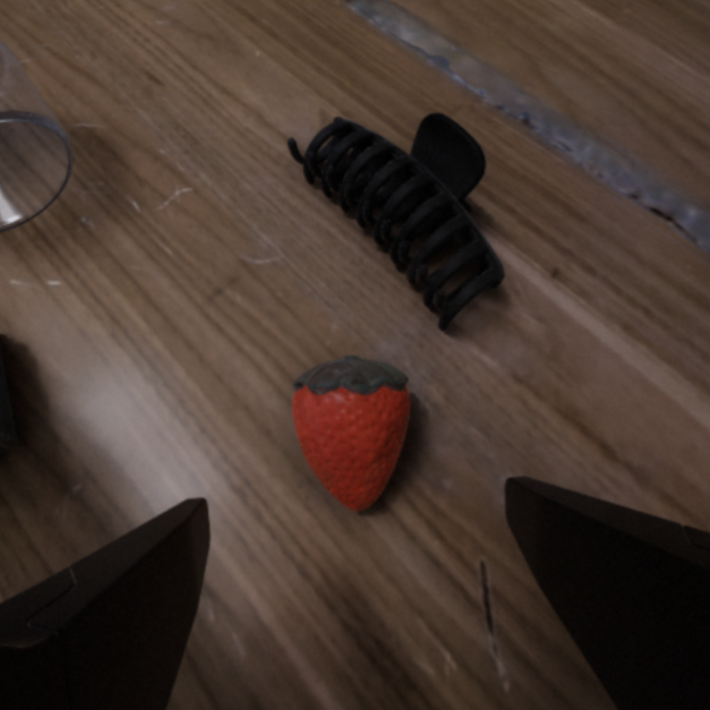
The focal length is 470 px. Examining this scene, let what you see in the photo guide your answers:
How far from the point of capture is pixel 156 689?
73 millimetres

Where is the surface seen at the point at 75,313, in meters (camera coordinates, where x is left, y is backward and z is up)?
(0.126, -0.198, 0.019)

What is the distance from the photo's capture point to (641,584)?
0.234 feet

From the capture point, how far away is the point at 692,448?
200mm

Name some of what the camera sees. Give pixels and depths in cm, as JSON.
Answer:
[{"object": "red strawberry", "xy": [352, 414], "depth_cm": 15.3}]

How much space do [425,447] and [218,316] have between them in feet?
0.339

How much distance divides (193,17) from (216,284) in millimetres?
189

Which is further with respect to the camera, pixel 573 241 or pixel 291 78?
pixel 291 78

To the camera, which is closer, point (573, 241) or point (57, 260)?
point (57, 260)

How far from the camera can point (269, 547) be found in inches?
6.85

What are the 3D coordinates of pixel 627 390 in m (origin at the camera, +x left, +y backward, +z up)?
(-0.110, -0.206, -0.013)

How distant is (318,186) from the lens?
230 millimetres

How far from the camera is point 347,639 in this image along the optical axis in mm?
167

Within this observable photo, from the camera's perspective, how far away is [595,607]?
81 mm

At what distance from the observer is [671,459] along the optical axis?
19.8 cm

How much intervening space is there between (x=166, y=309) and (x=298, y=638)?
138 mm

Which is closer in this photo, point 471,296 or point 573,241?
point 471,296

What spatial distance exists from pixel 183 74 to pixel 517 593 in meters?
0.299
